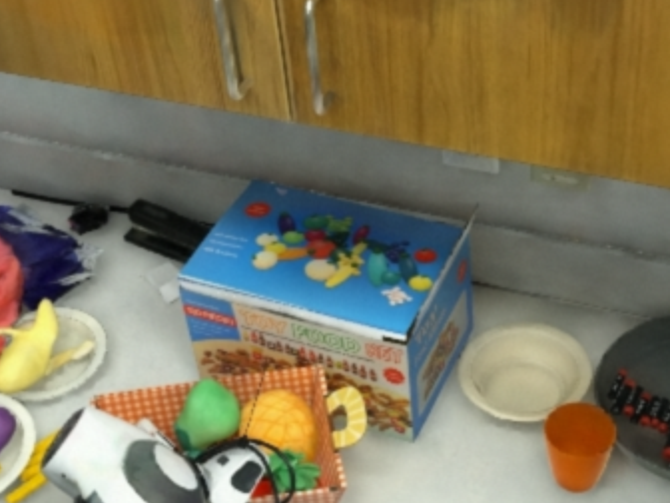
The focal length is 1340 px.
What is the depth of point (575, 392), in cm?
154.3
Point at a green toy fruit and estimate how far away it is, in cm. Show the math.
Pixel: (216, 420)
Endpoints: (173, 429), (237, 397)
Size in the image = sqrt((237 - 173)^2 + (429 - 397)^2) = 72 px
True size ≈ 7.9 cm
Depth = focal length * true size / size in the image = 1340 * 7.9 / 72 = 147.0 cm
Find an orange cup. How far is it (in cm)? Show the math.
Pixel: (577, 428)
Endpoints: (580, 401), (580, 493)
Size in the image = 493 - 401 = 92 px
True size ≈ 10.1 cm
Depth = focal length * true size / size in the image = 1340 * 10.1 / 92 = 147.1 cm
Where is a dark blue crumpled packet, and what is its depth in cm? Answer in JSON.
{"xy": [50, 270], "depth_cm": 175.2}
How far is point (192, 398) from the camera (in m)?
1.48
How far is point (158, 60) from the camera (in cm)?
116.8
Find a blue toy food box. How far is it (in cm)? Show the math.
Pixel: (318, 294)
Endpoints: (179, 294), (472, 325)
Size in the image = sqrt((472 - 179)^2 + (325 - 294)^2) = 295 px
True size ≈ 35.8 cm
Depth = focal length * true size / size in the image = 1340 * 35.8 / 295 = 162.6 cm
